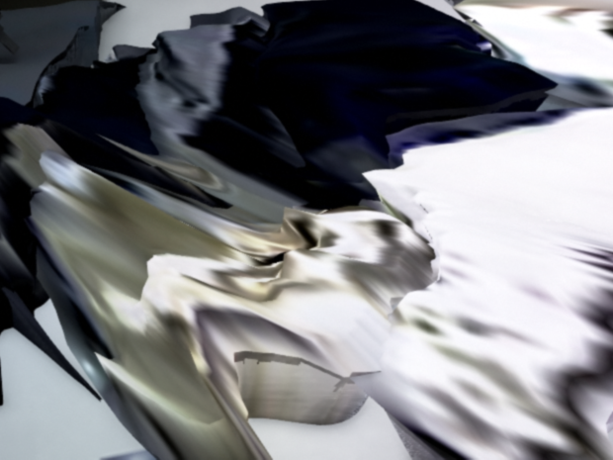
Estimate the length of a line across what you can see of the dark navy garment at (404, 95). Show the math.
Actual size ≈ 42.0 cm
Opposite edges: (269, 108), (553, 82)
Size in pixels = √((553 − 269)² + (108 − 82)²) = 285 px
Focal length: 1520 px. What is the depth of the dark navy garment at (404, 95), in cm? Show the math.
Distance from the camera = focal length × actual size ÷ size in pixels = 1520 × 42.0 ÷ 285 = 224.0 cm
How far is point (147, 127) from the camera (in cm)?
216.9
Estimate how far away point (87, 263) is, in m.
1.930
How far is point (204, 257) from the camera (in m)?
1.949
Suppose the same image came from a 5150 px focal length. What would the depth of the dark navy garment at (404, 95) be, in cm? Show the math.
Distance from the camera = focal length × actual size ÷ size in pixels = 5150 × 42.0 ÷ 285 = 758.9 cm
